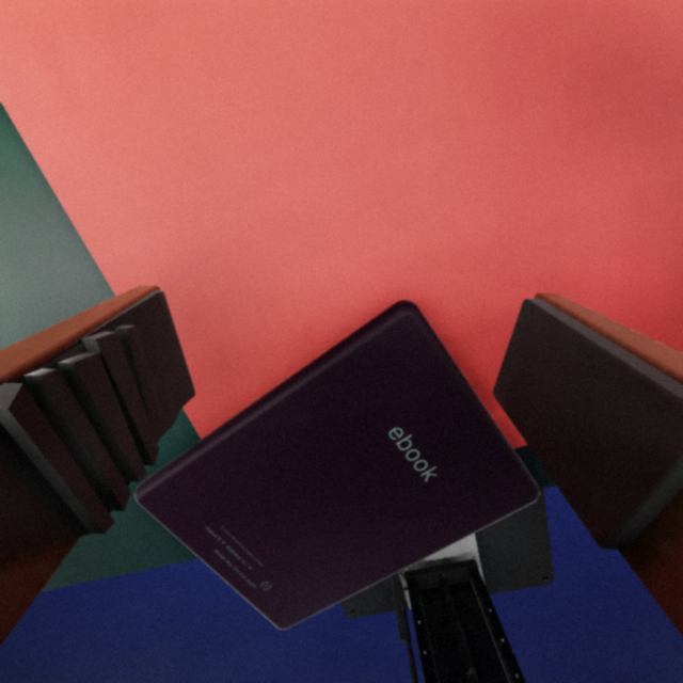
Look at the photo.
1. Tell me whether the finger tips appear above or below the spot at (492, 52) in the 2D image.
below
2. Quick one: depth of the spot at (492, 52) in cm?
9.6
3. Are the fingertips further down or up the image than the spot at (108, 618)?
up
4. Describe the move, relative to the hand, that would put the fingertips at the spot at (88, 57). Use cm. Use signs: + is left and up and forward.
(8.6, 6.9, 7.4)
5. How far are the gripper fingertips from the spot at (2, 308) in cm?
15.6
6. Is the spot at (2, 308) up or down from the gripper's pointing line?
down
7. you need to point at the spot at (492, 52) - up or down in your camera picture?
up
